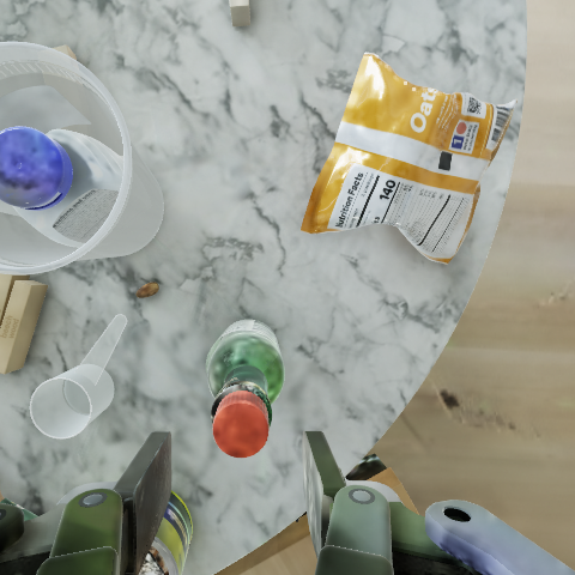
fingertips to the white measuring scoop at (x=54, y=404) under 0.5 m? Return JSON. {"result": true}
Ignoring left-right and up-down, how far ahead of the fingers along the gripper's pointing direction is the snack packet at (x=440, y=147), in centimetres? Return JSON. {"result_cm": 12.8}
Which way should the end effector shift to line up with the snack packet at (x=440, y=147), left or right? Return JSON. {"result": "right"}
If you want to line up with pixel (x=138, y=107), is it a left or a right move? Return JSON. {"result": "left"}
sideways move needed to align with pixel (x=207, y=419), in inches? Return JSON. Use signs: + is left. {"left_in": 1.4}
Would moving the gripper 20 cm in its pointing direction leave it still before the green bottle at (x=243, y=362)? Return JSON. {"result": false}
